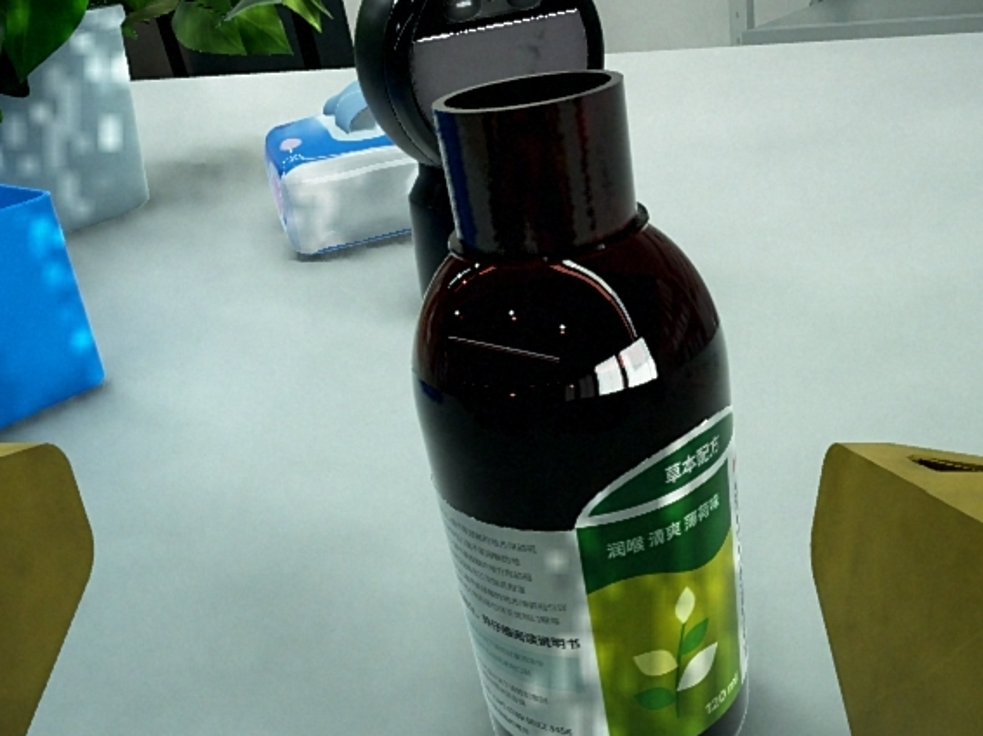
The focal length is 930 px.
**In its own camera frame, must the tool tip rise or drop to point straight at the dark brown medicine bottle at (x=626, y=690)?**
down

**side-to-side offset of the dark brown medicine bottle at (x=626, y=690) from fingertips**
right: 2.1 cm

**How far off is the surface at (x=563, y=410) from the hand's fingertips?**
3.2 cm

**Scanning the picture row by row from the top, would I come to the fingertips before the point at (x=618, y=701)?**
yes

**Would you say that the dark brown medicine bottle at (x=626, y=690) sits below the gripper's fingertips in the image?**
yes

